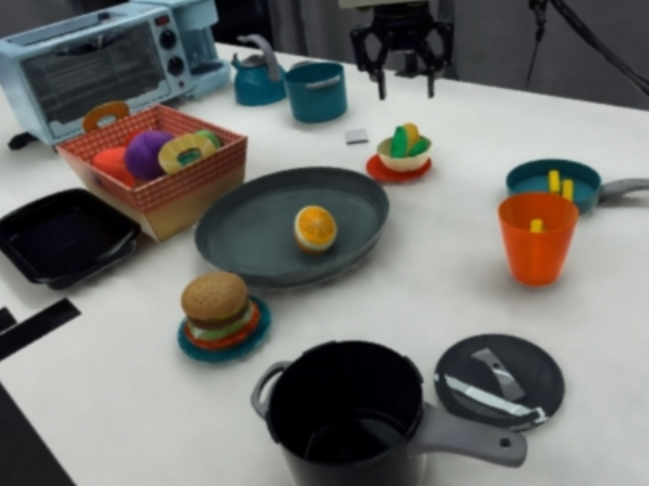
(1) hey which is further back, the light blue toaster oven at (135, 67) or the black tray at (83, 236)
Answer in a sentence.
Solution: It would be the light blue toaster oven.
(2) Find the depth of the teal pot at (307, 80). Tell me briefly.
Solution: Roughly 1118 mm from the viewpoint.
(3) Can you tell how far the toy corn at (407, 144) is from the camera? Tell me briefly.
Solution: Somewhere near 831 mm.
(4) In the actual world, the black tray at (83, 236) is how far from the teal pot at (307, 80)? Answer in a sentence.
Solution: That's roughly 513 mm.
